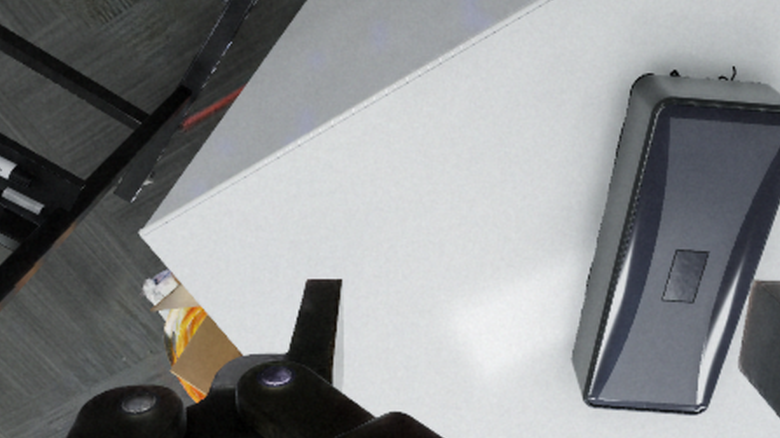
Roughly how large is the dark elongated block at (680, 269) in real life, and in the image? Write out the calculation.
Actual size ~ 12.4 cm
Edges: (647, 411), (725, 78)
Apparent size = sqrt((725 - 647)**2 + (411 - 78)**2) = 342 px
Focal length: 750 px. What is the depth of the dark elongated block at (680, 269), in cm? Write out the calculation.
Depth = focal length * actual size / apparent size = 750 * 12.4 / 342 = 27.2 cm
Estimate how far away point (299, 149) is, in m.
0.27
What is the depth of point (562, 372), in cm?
30.7
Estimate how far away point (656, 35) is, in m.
0.24
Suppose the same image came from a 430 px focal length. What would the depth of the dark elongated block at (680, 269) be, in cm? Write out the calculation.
Depth = focal length * actual size / apparent size = 430 * 12.4 / 342 = 15.6 cm
